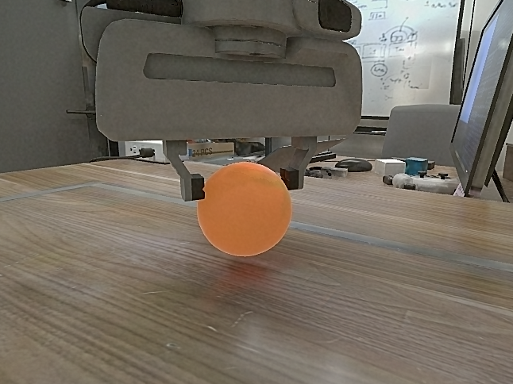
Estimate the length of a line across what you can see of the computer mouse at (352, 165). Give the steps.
Physical span: about 11.4 cm
Opposite edges: (335, 165), (371, 165)
Span in the image = 371 - 335 = 36 px
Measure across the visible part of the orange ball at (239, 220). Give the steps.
Physical span: about 7.3 cm
Opposite edges: (226, 252), (263, 165)
Span in the image = sqrt((263 - 226)^2 + (252 - 165)^2) = 95 px
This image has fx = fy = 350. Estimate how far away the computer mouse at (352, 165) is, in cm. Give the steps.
Distance = focal length * physical span / span in the image = 350 * 11.4 / 36 = 110.8 cm
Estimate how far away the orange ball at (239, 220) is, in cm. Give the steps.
Distance = focal length * physical span / span in the image = 350 * 7.3 / 95 = 26.9 cm
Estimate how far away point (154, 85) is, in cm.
21.9
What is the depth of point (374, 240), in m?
0.35
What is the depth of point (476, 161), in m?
0.56
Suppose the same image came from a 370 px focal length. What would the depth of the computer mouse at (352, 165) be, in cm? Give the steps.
Distance = focal length * physical span / span in the image = 370 * 11.4 / 36 = 117.2 cm
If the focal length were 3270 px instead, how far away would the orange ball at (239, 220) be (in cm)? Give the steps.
Distance = focal length * physical span / span in the image = 3270 * 7.3 / 95 = 251.3 cm
